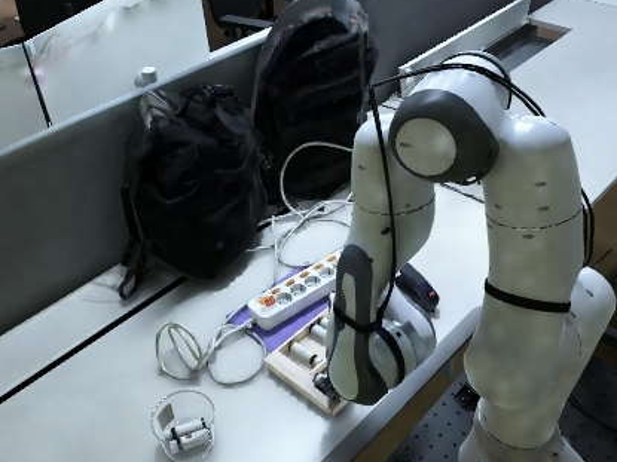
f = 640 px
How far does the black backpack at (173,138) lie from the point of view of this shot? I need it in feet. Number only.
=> 4.5
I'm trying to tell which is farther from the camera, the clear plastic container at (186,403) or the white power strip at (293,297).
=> white power strip
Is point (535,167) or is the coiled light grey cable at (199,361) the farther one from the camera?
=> coiled light grey cable at (199,361)
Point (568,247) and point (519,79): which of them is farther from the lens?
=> point (519,79)
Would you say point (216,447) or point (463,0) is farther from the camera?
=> point (463,0)
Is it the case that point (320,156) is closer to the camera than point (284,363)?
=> no
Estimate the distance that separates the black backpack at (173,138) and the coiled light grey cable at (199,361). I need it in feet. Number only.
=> 1.6
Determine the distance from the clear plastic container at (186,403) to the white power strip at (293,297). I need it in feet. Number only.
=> 1.1
